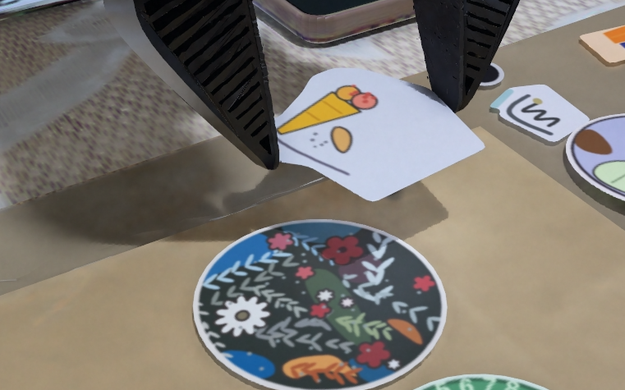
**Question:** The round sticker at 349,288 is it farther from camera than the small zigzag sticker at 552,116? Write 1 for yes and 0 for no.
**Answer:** 0

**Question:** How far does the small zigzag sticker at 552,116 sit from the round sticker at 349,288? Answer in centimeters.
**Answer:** 10.4

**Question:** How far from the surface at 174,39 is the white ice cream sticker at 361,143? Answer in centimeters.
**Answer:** 5.8

